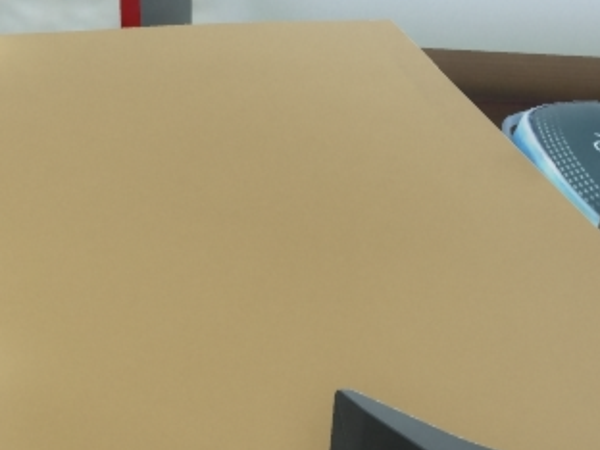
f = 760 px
### Please verify whether the lens is less than 460mm from the spot at (508, 177). True or false?
True.

### Which one is more in the foreground, the spot at (27, 243) or the spot at (358, 66)?
The spot at (27, 243) is closest.

### Range to the spot at (193, 443) in millimetres?
Close to 141mm.

### Between the spot at (545, 200) and the spot at (337, 133), how much farther out is the latter in millimetres?
38mm more distance.

### What's the length of the vector from the spot at (27, 243) to the spot at (337, 133) in millimetres?
117mm or so.

